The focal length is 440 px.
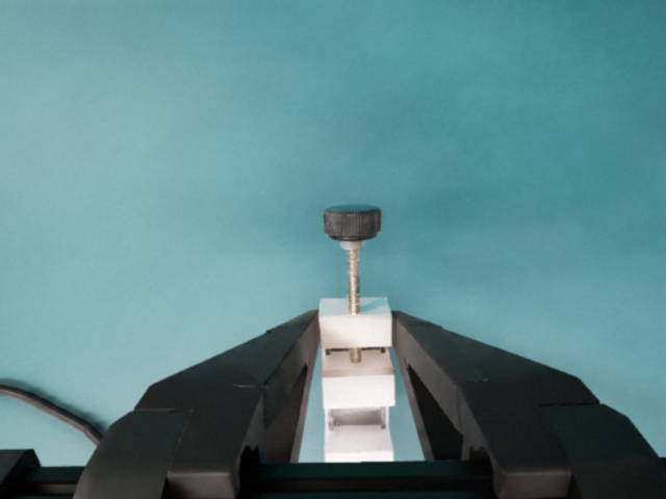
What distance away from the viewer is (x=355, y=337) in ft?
0.49

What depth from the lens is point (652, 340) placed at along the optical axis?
190 mm

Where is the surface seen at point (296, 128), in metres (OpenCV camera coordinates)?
(-0.017, -0.057, 0.208)

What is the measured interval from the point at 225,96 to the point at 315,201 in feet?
0.22

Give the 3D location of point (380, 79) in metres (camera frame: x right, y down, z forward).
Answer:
(0.022, -0.078, 0.204)

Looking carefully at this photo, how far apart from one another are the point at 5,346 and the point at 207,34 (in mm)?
184

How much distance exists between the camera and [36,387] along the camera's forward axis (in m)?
0.22

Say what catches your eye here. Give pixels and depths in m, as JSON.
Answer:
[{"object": "white block holder", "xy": [344, 388], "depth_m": 0.151}]

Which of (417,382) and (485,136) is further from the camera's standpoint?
(485,136)

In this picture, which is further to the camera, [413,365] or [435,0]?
[435,0]

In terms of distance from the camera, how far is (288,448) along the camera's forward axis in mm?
120

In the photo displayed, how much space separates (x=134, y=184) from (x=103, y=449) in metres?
0.16

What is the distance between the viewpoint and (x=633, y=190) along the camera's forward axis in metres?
0.19

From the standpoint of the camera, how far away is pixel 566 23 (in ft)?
0.64

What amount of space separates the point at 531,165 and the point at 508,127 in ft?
0.07

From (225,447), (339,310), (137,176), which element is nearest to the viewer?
(225,447)

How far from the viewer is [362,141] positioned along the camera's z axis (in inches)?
8.06

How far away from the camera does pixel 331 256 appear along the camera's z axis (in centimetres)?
20.5
